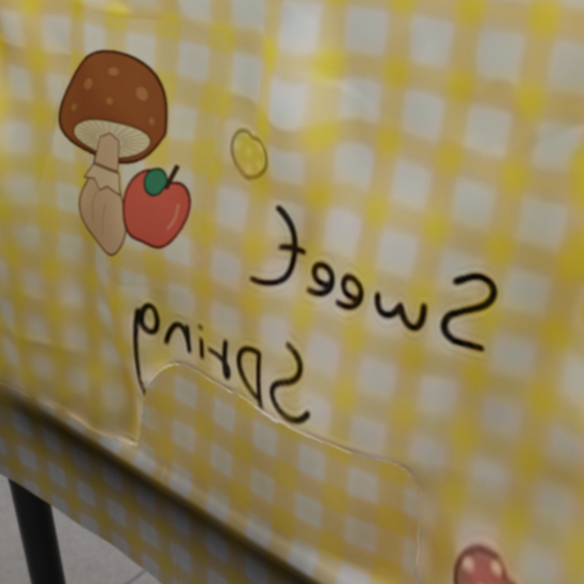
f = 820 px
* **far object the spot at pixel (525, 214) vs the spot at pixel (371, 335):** the spot at pixel (371, 335)
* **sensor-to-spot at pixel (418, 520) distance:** 52 cm
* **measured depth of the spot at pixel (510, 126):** 41 cm
